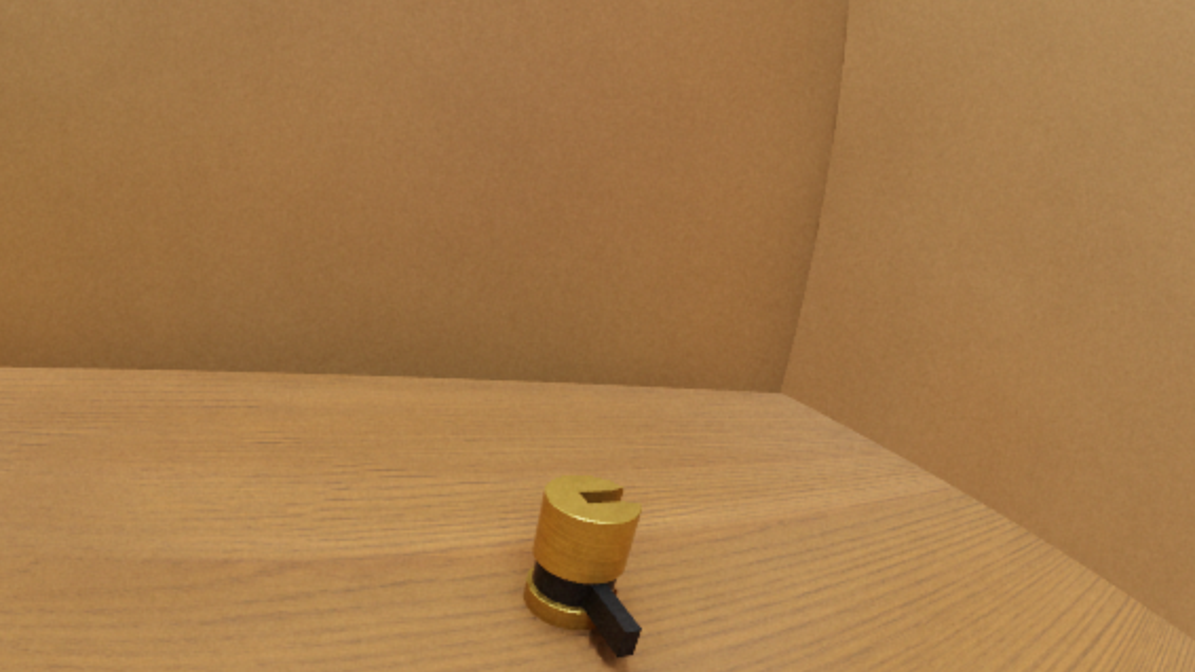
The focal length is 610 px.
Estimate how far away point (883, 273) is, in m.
0.385
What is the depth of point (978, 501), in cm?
31.2
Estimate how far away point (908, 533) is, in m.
0.257
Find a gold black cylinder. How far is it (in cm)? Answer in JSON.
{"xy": [598, 516], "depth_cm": 15.6}
